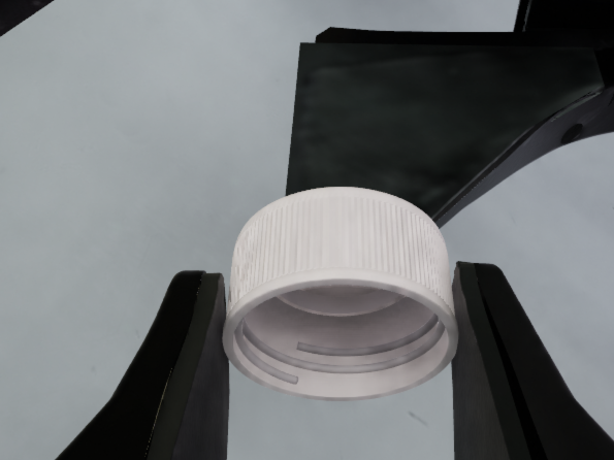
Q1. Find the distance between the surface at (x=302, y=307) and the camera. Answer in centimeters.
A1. 12.6 cm.

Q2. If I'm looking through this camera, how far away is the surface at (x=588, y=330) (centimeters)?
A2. 46.3 cm.

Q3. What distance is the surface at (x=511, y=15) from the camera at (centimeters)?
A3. 60.0 cm.

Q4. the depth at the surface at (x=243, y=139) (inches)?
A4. 16.1 in.

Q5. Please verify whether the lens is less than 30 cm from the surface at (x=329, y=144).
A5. Yes.

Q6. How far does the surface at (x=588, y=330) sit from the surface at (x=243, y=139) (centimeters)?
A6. 21.2 cm.

